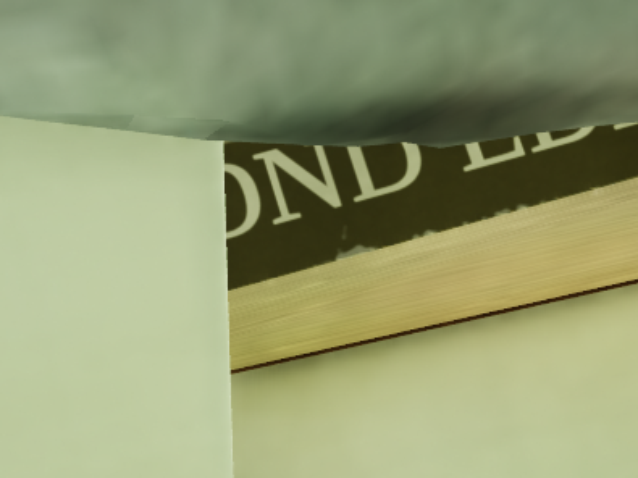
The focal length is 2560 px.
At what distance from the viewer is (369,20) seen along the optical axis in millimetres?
161

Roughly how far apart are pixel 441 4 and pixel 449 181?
0.17 m

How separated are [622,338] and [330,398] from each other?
4.2 cm

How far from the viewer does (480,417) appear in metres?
0.35

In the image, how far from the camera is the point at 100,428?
0.24 metres

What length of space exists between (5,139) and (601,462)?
0.17m

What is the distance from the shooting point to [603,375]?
1.157 feet

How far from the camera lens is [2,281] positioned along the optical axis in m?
0.21

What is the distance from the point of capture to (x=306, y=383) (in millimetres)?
352

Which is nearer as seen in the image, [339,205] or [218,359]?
[218,359]

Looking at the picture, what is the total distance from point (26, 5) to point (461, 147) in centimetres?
19.3

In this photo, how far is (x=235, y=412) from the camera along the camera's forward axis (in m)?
0.35

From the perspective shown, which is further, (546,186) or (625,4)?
(546,186)

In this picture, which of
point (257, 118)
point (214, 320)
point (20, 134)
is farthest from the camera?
point (214, 320)

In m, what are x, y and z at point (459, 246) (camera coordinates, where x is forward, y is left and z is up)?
(0.337, -0.019, -0.001)

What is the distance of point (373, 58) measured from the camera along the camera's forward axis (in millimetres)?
164

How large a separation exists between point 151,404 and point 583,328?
12.6 centimetres

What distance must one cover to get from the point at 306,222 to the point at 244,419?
0.03 metres

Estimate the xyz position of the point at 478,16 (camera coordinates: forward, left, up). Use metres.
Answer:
(0.168, -0.010, 0.015)

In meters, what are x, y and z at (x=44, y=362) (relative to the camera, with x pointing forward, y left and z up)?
(0.229, 0.025, -0.011)

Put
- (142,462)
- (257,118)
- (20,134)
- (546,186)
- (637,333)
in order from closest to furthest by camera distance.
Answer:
1. (257,118)
2. (20,134)
3. (142,462)
4. (546,186)
5. (637,333)

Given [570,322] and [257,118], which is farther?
[570,322]

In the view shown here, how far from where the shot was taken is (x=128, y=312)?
225mm
